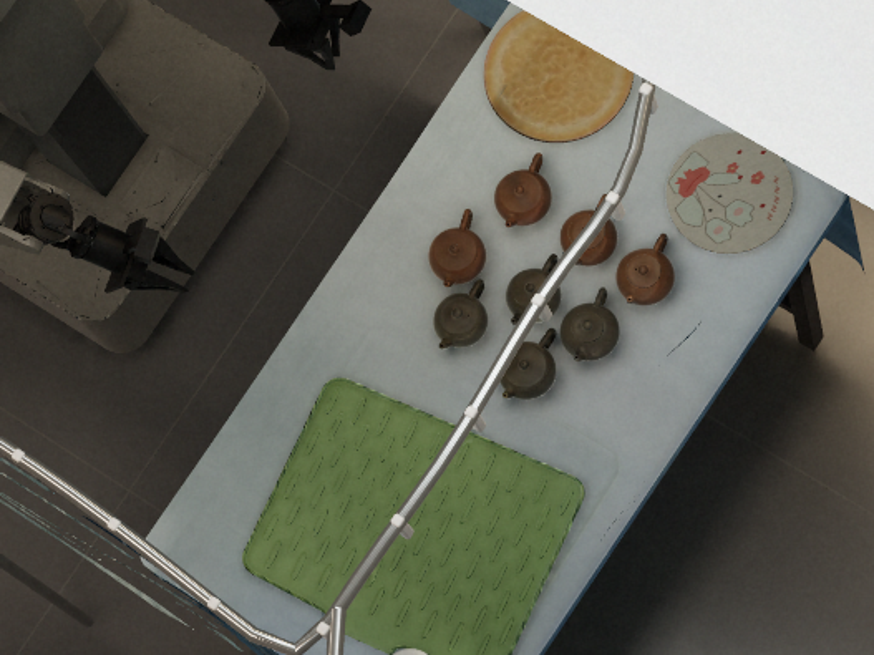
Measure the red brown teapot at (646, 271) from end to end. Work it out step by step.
Actual size ≈ 8.1 cm
Edges: (615, 277), (673, 266)
Size in the image = √((673 − 615)² + (277 − 266)²) = 59 px
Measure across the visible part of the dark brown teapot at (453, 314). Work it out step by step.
Actual size ≈ 7.5 cm
Edges: (433, 317), (487, 311)
Size in the image = √((487 − 433)² + (317 − 311)²) = 54 px
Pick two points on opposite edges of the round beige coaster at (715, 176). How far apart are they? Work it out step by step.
Actual size ≈ 17.6 cm
Edges: (673, 167), (784, 222)
Size in the image = √((784 − 673)² + (222 − 167)²) = 124 px
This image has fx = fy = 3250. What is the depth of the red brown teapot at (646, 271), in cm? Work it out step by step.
Depth = focal length × actual size / size in the image = 3250 × 8.1 / 59 = 446.2 cm
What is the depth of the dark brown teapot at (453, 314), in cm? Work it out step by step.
Depth = focal length × actual size / size in the image = 3250 × 7.5 / 54 = 451.4 cm
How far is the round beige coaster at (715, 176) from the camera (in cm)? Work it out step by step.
Depth = focal length × actual size / size in the image = 3250 × 17.6 / 124 = 461.3 cm
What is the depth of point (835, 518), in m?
5.126
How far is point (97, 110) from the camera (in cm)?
499.9
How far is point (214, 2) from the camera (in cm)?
553.2
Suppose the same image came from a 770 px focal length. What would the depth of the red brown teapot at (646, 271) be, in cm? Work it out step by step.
Depth = focal length × actual size / size in the image = 770 × 8.1 / 59 = 105.7 cm
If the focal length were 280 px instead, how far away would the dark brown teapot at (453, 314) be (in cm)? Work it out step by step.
Depth = focal length × actual size / size in the image = 280 × 7.5 / 54 = 38.9 cm
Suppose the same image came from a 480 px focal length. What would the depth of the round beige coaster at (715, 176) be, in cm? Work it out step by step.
Depth = focal length × actual size / size in the image = 480 × 17.6 / 124 = 68.1 cm
